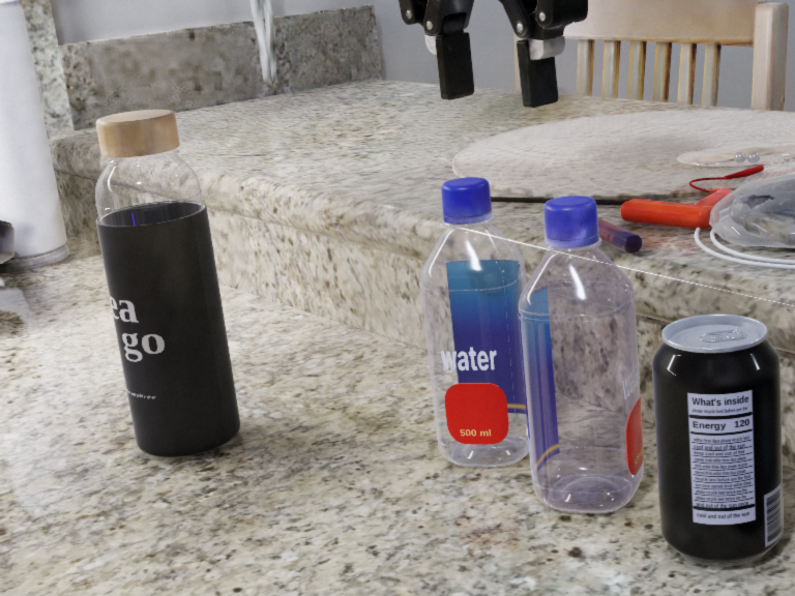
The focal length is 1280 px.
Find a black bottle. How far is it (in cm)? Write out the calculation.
Position in the image: (142, 254)
Edges: (142, 156), (189, 455)
Apparent size = √((189 - 142)² + (455 - 156)²) = 303 px
Real size ≈ 20.3 cm
Depth = focal length × real size / apparent size = 1280 × 20.3 / 303 = 85.8 cm
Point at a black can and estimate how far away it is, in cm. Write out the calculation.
Position in the image: (713, 417)
Edges: (714, 314), (721, 566)
Apparent size = √((721 - 714)² + (566 - 314)²) = 252 px
Real size ≈ 13.3 cm
Depth = focal length × real size / apparent size = 1280 × 13.3 / 252 = 67.6 cm
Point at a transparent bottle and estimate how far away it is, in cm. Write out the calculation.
Position in the image: (580, 466)
Edges: (572, 248), (588, 513)
Apparent size = √((588 - 572)² + (513 - 248)²) = 265 px
Real size ≈ 15.4 cm
Depth = focal length × real size / apparent size = 1280 × 15.4 / 265 = 74.4 cm
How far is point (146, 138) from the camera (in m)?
0.82
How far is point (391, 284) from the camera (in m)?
1.06
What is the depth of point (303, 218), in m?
1.13
